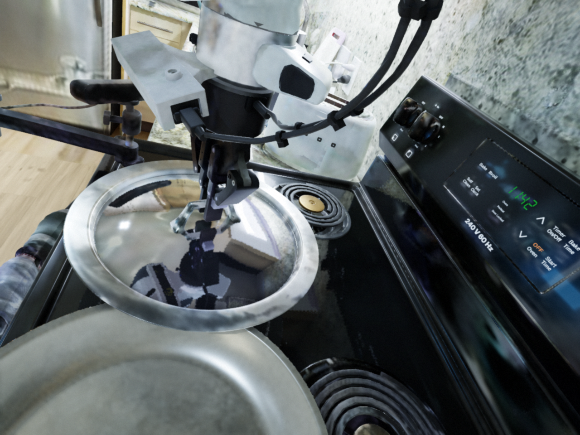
**Question:** Is it the case that the burner seen at (x=312, y=201) is closer to the camera than the surface at (x=354, y=33)?
**Answer:** Yes.

**Question:** Quick one: depth of the range knob seen at (x=404, y=114)?
**Answer:** Approximately 680 mm.

**Question:** Say the depth of the silver pan lid seen at (x=128, y=218).
**Answer:** The camera is 411 mm from the silver pan lid seen at (x=128, y=218).

**Question:** What's the range from the camera to the surface at (x=447, y=186)?
**Answer:** I'd say 556 mm.

**Question:** Does the gap between the lens and the surface at (x=459, y=42) exceed 400 mm?
**Answer:** Yes.

